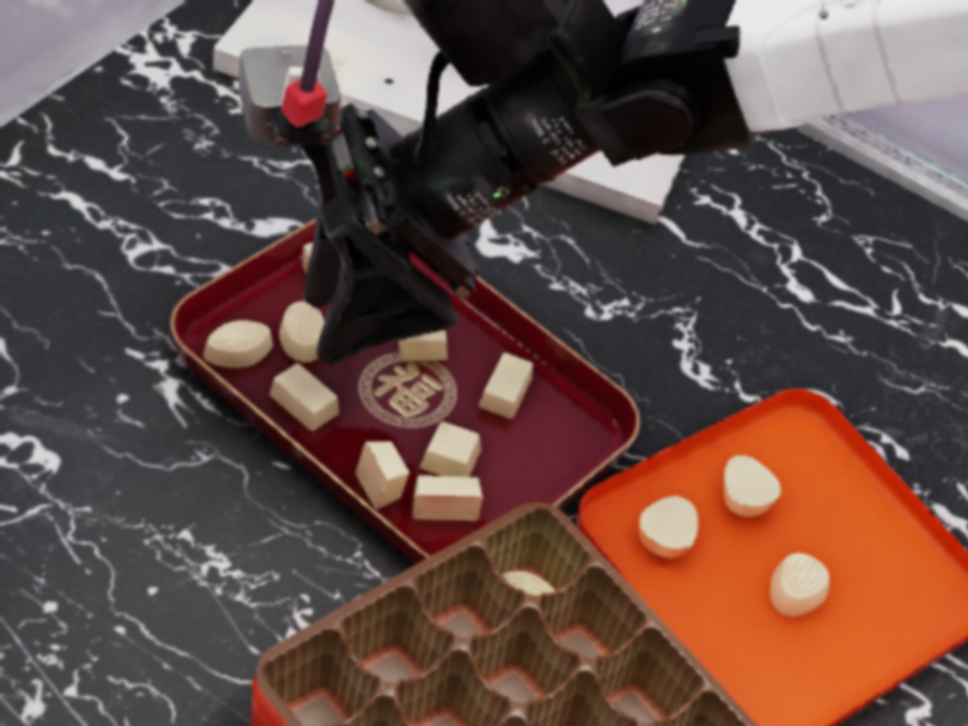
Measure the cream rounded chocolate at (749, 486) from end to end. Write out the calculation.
Real size: about 3.3 cm
Edges: (723, 486), (779, 486)
Size in the image = 779 - 723 = 56 px
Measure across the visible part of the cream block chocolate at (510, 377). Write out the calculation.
Real size: about 3.6 cm
Edges: (495, 412), (519, 358)
Size in the image = sqrt((519 - 495)^2 + (412 - 358)^2) = 59 px
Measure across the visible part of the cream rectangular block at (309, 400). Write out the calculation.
Real size: about 3.7 cm
Edges: (278, 374), (330, 418)
Size in the image = sqrt((330 - 278)^2 + (418 - 374)^2) = 68 px
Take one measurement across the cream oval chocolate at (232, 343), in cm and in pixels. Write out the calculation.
Real size: about 3.7 cm
Edges: (205, 343), (272, 343)
Size in the image = 272 - 205 = 67 px
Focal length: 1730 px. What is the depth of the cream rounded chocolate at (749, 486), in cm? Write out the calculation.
Distance from the camera = focal length * real size / size in the image = 1730 * 3.3 / 56 = 101.9 cm
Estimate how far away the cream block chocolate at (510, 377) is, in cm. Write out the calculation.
Distance from the camera = focal length * real size / size in the image = 1730 * 3.6 / 59 = 105.6 cm
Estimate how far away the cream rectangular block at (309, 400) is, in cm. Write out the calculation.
Distance from the camera = focal length * real size / size in the image = 1730 * 3.7 / 68 = 94.1 cm
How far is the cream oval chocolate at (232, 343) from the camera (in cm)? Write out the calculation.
Distance from the camera = focal length * real size / size in the image = 1730 * 3.7 / 67 = 95.5 cm
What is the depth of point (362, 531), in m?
0.93
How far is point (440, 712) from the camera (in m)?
0.85
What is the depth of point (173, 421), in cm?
94.6
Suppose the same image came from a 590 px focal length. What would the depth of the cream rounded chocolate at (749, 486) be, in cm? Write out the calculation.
Distance from the camera = focal length * real size / size in the image = 590 * 3.3 / 56 = 34.8 cm
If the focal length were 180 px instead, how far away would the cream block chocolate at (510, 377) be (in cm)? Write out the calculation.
Distance from the camera = focal length * real size / size in the image = 180 * 3.6 / 59 = 11.0 cm
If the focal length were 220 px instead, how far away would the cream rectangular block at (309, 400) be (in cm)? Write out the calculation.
Distance from the camera = focal length * real size / size in the image = 220 * 3.7 / 68 = 12.0 cm
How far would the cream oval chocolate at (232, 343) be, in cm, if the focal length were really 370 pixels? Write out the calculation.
Distance from the camera = focal length * real size / size in the image = 370 * 3.7 / 67 = 20.4 cm
